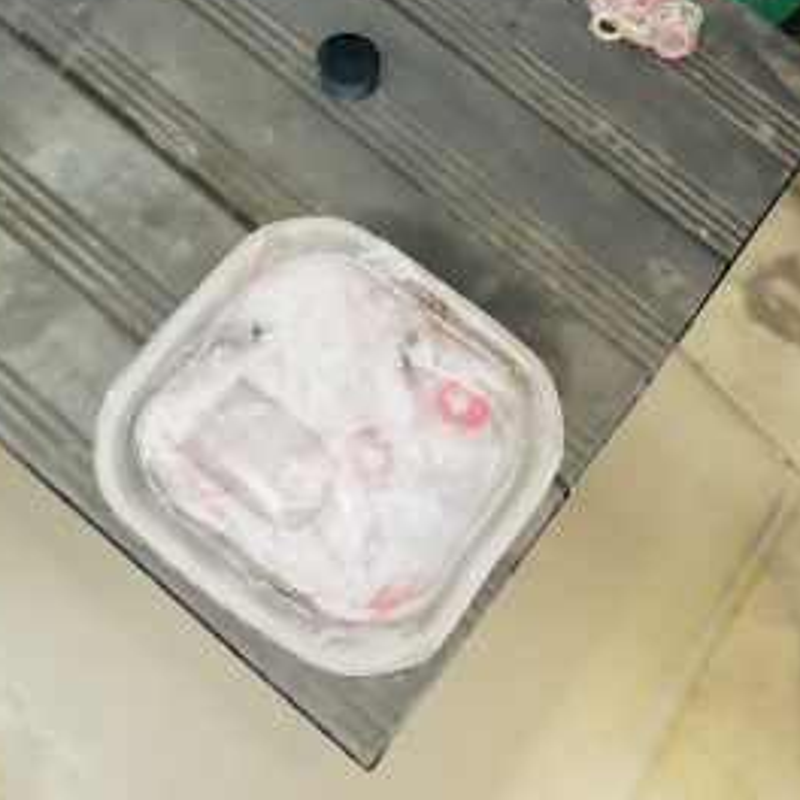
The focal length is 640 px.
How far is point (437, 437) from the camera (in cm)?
24.3
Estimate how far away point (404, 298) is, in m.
0.274
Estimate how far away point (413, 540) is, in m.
0.238
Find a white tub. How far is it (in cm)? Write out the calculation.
Pixel: (301, 631)
Endpoints: (166, 323), (494, 563)
Size in pixels = √((494 − 166)² + (563 − 323)²) = 406 px
Actual size ≈ 15.0 cm
Distance = focal length × actual size / size in pixels = 640 × 15.0 / 406 = 23.6 cm
